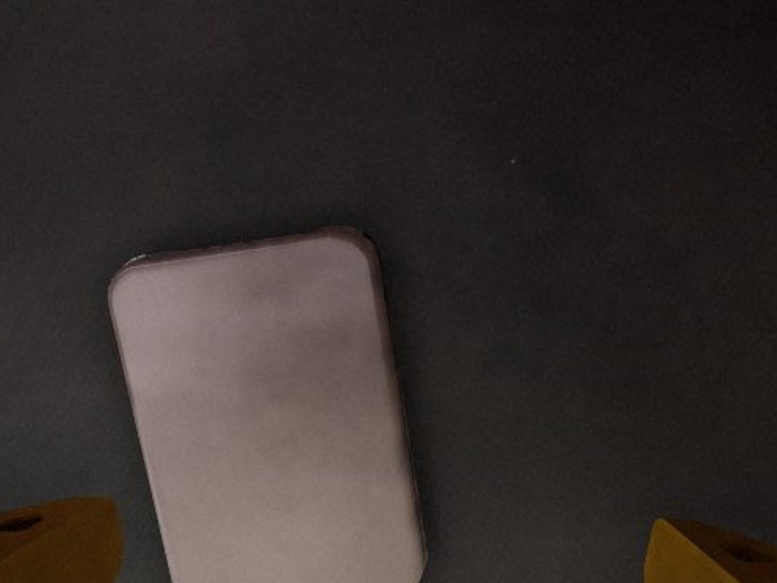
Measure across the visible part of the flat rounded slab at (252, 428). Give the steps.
True size ≈ 6.0 cm
Opposite edges: (141, 446), (405, 404)
Size in the image = sqrt((405 - 141)^2 + (446 - 404)^2) = 267 px
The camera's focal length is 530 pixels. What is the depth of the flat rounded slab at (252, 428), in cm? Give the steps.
Depth = focal length * true size / size in the image = 530 * 6.0 / 267 = 11.9 cm
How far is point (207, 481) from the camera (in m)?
0.12
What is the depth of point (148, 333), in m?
0.12
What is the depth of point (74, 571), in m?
0.08
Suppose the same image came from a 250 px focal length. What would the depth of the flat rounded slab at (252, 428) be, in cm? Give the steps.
Depth = focal length * true size / size in the image = 250 * 6.0 / 267 = 5.6 cm
